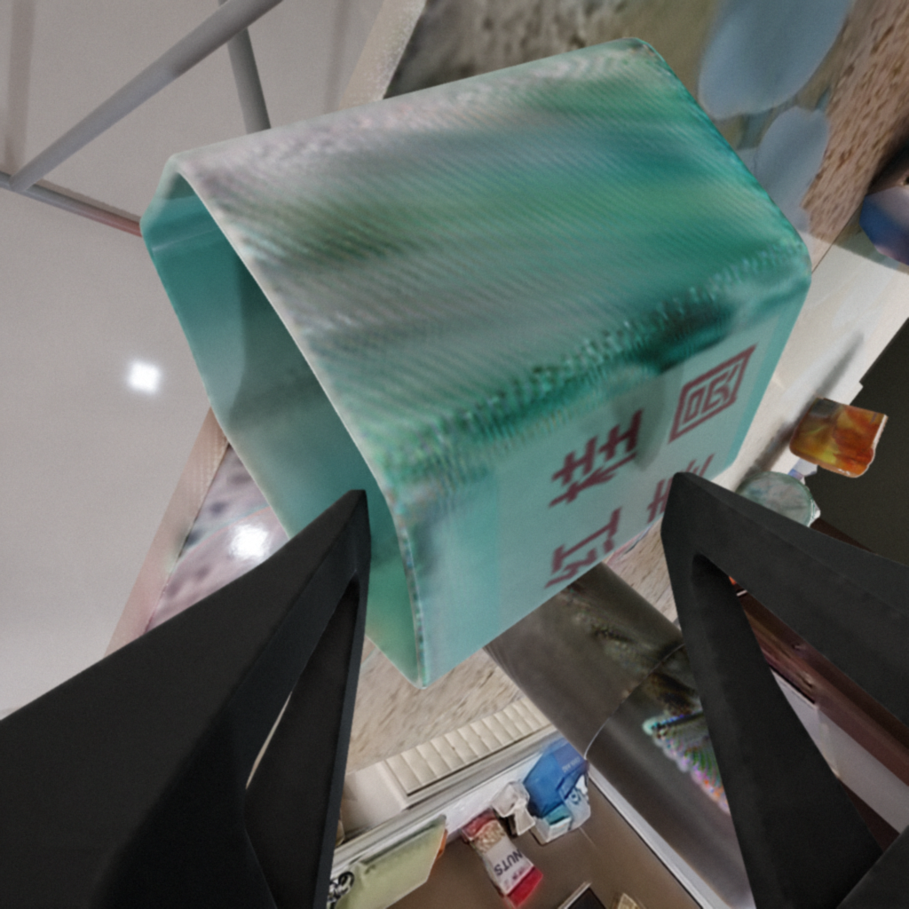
Relative to my fingertips, how far to the side is the teal hexagonal tub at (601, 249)?
Answer: right: 11 millimeters
how far is the teal hexagonal tub in front of gripper along the direction its pointing
Answer: 11 millimeters
Point (635, 146) sits on which side of the fingers, left or right?
(A) right
(B) left
Answer: (A)
Point (885, 198), left or right of the fingertips, and how much?
(A) left: 239 millimeters
(B) right: 239 millimeters
Answer: (B)
How far sideways must you move the gripper to be aligned with point (687, 250)?
(A) left: 27 millimeters
(B) right: 27 millimeters
Answer: (B)
